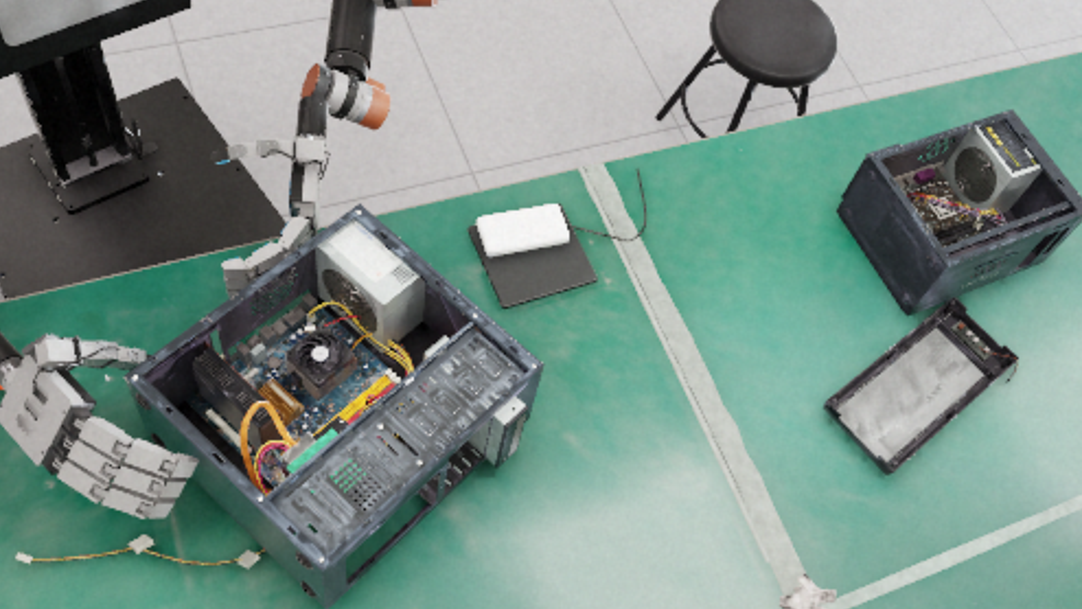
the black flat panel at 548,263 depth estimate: 6ft
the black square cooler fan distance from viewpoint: 5ft
